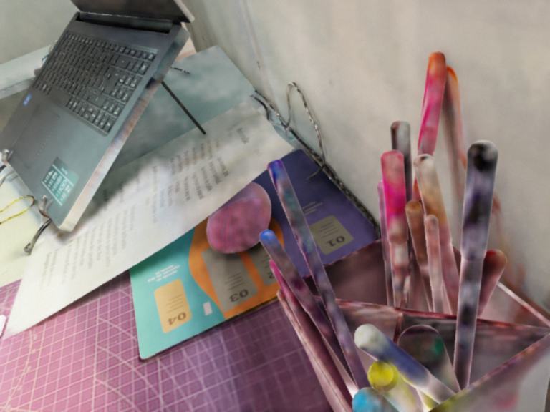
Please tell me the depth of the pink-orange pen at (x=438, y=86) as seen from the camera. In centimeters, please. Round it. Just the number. 18
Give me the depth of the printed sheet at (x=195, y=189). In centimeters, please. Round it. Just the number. 43
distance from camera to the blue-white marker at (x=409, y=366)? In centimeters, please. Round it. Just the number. 14
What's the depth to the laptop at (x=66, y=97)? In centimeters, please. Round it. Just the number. 59
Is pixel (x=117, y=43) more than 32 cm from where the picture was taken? yes
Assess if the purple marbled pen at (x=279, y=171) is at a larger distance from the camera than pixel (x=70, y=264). no
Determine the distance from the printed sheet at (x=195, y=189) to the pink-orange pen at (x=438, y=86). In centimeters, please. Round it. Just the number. 28
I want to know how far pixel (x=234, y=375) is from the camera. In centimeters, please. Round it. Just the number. 30
